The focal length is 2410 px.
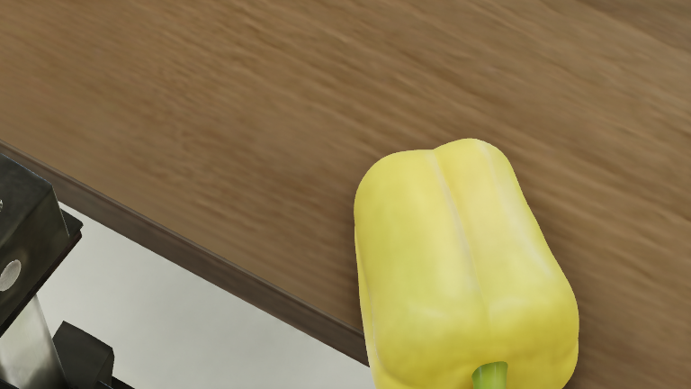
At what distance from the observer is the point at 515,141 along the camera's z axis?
581mm

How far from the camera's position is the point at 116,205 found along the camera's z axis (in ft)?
1.896

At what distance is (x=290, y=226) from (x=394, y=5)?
68mm

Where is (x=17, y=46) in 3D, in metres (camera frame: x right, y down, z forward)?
(-0.082, -0.037, 0.603)

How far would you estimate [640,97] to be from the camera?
0.585 m

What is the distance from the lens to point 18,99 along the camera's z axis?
1.952ft

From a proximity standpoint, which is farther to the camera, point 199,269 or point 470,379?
point 199,269

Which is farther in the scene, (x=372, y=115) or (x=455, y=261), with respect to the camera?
(x=372, y=115)

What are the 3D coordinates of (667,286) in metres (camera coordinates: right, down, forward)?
(0.075, 0.021, 0.558)

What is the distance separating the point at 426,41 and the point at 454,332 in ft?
0.367

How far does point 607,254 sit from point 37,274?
0.141 meters

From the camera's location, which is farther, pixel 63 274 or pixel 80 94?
pixel 63 274

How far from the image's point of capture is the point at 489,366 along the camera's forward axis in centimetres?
51.8

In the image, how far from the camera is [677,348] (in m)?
0.550

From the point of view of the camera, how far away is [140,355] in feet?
4.457

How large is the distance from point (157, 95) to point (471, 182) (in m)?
0.098

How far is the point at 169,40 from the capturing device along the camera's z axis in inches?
23.68
